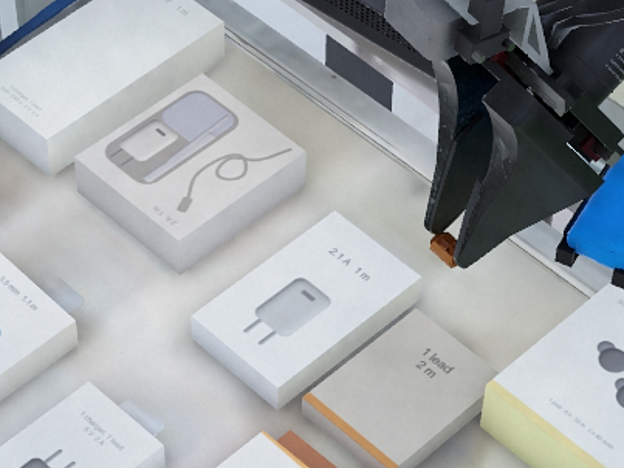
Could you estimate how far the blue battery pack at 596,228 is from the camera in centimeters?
As far as I can tell, the blue battery pack at 596,228 is 107.2 centimetres from the camera.
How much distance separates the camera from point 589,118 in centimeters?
Looking through the camera, point 589,118 is about 97.3 centimetres away.
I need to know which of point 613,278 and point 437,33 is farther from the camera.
Between point 613,278 and point 437,33, the object deeper in the scene is point 613,278.
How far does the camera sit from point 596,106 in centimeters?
The range from the camera to point 596,106 is 97.0 centimetres.
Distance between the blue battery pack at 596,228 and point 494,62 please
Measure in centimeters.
As the crow flies, the blue battery pack at 596,228 to point 494,62 is 15.4 centimetres.
